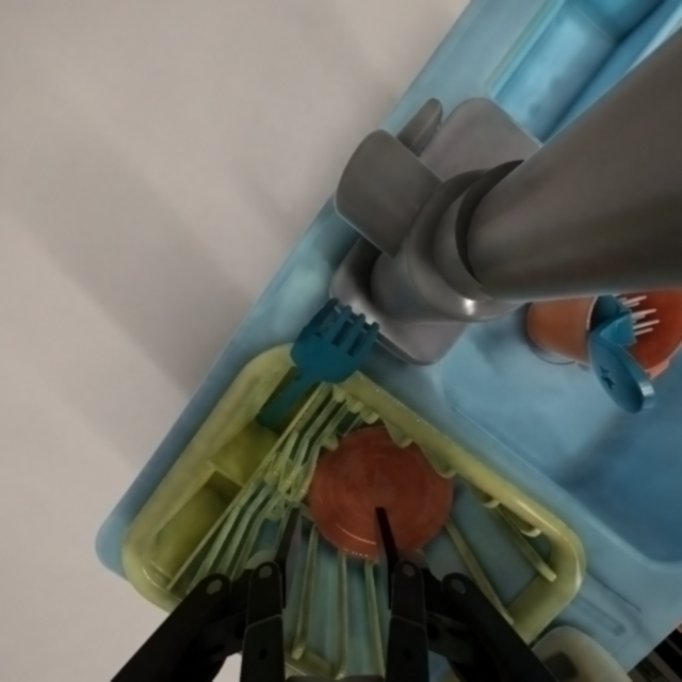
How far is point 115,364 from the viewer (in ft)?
0.632

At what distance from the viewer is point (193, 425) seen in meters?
0.096

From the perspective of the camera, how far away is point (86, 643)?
0.743 ft

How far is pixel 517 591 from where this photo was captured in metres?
0.107

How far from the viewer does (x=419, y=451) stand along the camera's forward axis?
0.148 meters

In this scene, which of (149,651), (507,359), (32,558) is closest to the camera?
(149,651)

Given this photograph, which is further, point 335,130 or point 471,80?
point 335,130

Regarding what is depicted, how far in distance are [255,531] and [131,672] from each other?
0.074 m

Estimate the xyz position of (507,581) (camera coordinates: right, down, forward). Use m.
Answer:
(0.087, 0.126, 0.112)

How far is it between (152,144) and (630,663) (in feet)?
1.470

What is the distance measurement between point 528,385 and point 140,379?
1.052ft

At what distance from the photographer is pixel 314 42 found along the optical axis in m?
0.165

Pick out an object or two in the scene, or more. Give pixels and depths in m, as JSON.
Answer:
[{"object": "yellow green basket", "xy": [213, 454], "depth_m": 0.095}, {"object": "blue toy fork", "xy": [320, 359], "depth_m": 0.077}, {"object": "blue toy utensil", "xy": [629, 395], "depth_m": 0.081}]

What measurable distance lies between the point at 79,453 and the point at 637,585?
0.406m

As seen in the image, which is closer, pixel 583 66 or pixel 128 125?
pixel 583 66

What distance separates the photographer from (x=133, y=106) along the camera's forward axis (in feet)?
0.554

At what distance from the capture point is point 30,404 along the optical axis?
19.6 cm

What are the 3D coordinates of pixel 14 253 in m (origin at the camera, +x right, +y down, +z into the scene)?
(-0.276, -0.074, 0.181)
